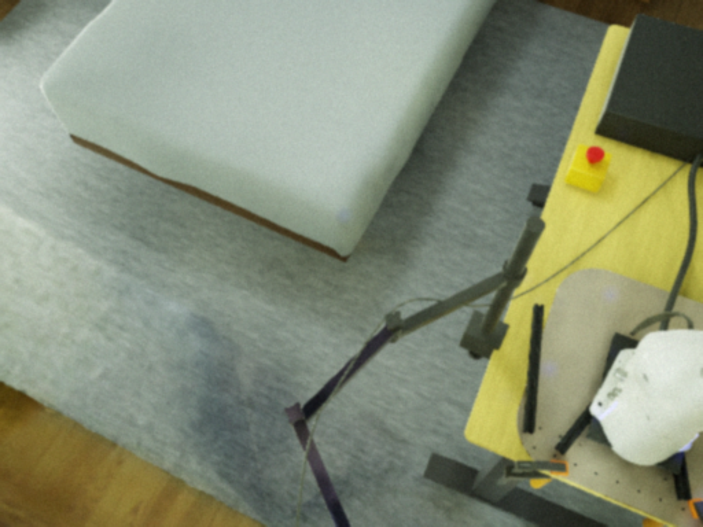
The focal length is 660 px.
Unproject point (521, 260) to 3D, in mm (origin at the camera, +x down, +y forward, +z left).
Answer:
(-6, 1064, -275)

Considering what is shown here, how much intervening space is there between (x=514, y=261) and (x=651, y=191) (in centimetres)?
64.8

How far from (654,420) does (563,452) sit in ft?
0.68

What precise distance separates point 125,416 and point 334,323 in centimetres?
73.4

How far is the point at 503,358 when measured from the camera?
1347 mm

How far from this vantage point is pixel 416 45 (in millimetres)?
2097

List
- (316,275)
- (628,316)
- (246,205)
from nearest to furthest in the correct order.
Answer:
1. (628,316)
2. (246,205)
3. (316,275)

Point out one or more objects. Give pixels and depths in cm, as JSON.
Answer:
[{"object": "emergency stop button", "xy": [586, 177], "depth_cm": 149.8}]

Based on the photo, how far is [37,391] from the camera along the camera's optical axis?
2132 mm

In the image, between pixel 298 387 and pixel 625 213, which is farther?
pixel 298 387

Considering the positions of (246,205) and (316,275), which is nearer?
(246,205)

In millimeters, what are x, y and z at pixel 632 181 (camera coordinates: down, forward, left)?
(-192, 1546, -661)

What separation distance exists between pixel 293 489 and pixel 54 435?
77.8 centimetres

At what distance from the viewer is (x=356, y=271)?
2328 millimetres

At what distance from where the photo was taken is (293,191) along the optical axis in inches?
73.54

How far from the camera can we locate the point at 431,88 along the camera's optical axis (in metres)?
2.16

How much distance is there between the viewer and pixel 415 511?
1.96 metres

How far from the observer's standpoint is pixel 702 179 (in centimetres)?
154.7
